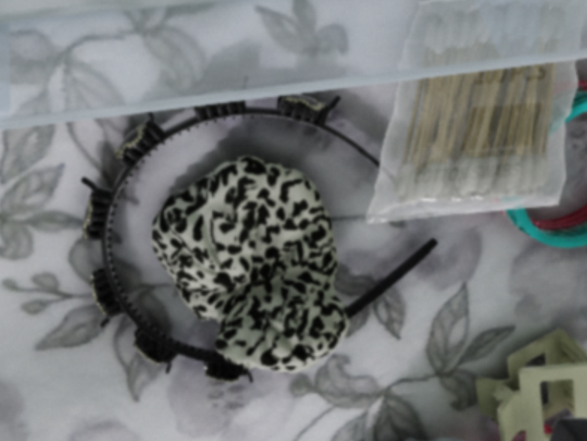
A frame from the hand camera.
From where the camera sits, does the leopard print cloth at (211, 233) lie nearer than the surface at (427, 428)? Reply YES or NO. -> YES
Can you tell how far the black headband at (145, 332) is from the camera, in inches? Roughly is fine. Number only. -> 10
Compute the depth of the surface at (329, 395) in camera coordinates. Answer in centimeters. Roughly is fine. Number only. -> 30
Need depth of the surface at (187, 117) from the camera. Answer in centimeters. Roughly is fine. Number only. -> 24
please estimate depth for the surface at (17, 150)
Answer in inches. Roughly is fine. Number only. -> 9
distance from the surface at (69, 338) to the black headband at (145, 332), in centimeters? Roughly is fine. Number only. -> 4
